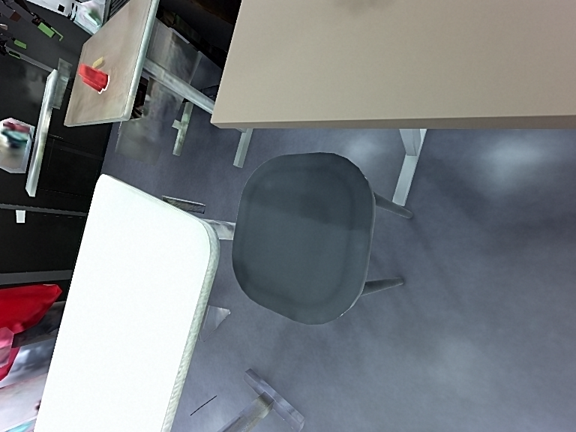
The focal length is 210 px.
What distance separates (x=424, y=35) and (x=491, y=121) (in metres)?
0.089

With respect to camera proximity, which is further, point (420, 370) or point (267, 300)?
point (420, 370)

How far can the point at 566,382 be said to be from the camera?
0.647 metres

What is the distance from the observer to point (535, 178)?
2.424 feet

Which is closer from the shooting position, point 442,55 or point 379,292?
point 442,55

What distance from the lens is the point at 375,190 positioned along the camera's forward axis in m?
1.029

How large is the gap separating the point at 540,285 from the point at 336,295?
0.827 m

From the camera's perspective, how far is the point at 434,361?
0.824m

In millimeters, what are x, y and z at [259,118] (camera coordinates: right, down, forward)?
(-35, -122, 268)

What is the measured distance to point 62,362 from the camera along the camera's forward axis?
2.017 ft

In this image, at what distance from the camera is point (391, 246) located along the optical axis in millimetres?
960

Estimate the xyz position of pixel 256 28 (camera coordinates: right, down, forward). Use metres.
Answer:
(-0.044, -0.258, 0.295)

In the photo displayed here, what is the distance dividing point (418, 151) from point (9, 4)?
5.333ft

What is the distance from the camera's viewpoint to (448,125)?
166mm

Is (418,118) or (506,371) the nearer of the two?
(418,118)

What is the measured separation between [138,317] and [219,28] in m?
1.435

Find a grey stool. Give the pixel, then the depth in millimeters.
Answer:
[304, 280], 395 millimeters

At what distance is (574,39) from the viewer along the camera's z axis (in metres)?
0.126
